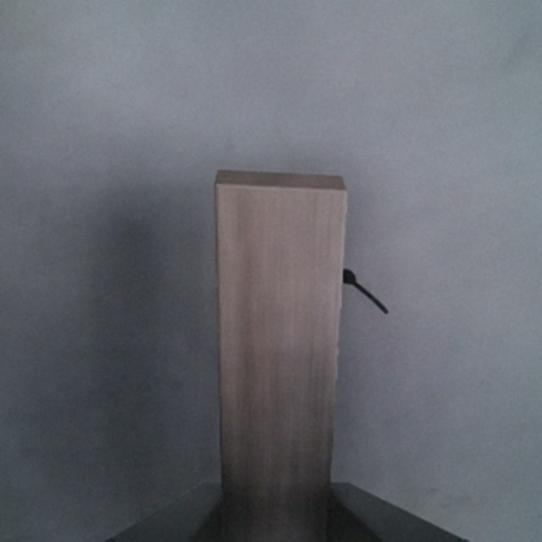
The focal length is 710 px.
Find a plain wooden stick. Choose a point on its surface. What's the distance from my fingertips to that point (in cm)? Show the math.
Where the fingertips would meet: at (283, 501), depth ≈ 12.1 cm
Plain wooden stick: at (292, 389), depth ≈ 10.5 cm
Ahead = object depth − fingertip depth = 10.5 − 12.1 = -1.6 cm
Right of the fingertips ≈ 0.1 cm
Down from the fingertips ≈ -2.2 cm
Total distance = √(ahead² + right² + down²) = √((-1.6)² + 0.1² + (-2.2)²) = 2.7 cm
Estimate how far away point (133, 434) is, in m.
0.150
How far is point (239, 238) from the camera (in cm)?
9.6
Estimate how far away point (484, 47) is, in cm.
11.7
